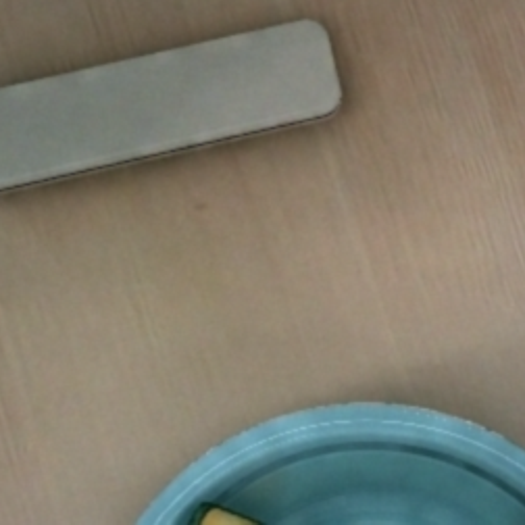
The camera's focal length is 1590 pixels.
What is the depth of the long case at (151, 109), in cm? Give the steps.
Actual size ≈ 4.7 cm
Edges: (139, 56), (162, 156)
Size in the image = sqrt((162 - 139)^2 + (156 - 56)^2) = 103 px
Distance = focal length * actual size / size in the image = 1590 * 4.7 / 103 = 72.6 cm
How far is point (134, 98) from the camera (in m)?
0.722
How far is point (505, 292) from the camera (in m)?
0.726
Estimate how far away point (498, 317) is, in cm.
72.4
